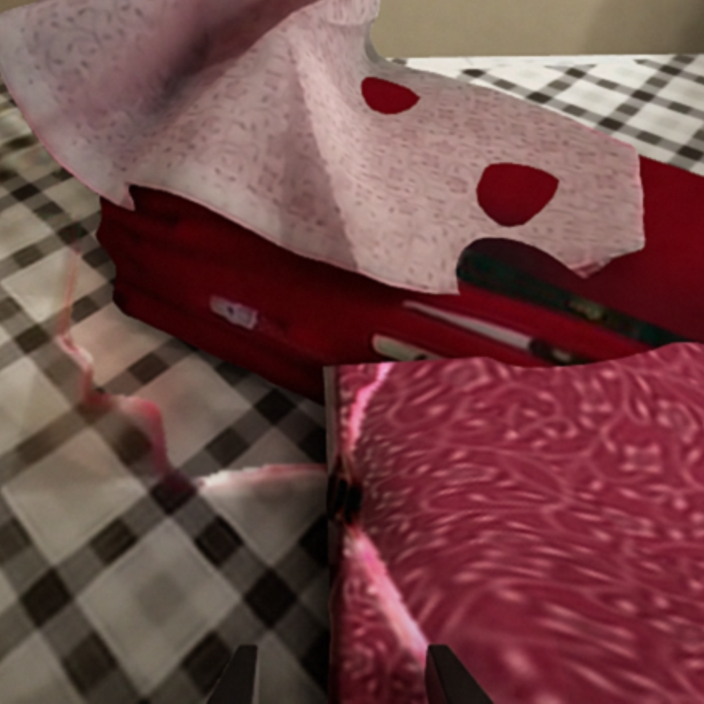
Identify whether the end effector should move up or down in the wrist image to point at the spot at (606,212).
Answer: up
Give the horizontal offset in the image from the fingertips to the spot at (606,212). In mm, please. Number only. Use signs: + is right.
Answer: 88
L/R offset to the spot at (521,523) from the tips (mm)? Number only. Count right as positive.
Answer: 46
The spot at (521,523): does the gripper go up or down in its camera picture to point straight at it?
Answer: up
